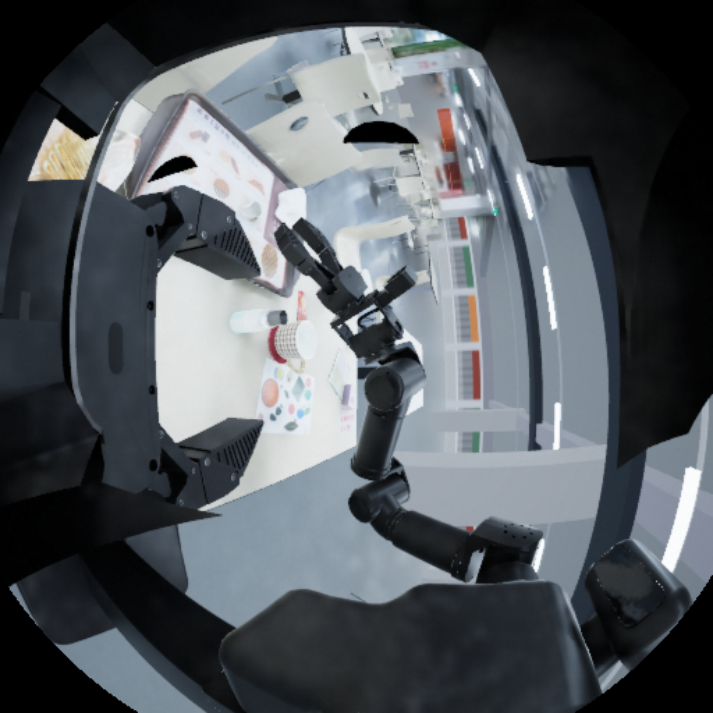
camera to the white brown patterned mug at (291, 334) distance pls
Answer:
53.9 cm
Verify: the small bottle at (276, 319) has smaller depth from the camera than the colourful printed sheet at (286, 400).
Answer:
Yes
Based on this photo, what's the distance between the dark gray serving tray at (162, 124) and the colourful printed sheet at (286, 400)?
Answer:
56.7 cm
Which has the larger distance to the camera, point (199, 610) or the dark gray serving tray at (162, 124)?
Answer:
Point (199, 610)
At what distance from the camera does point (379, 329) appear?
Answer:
49.3 cm
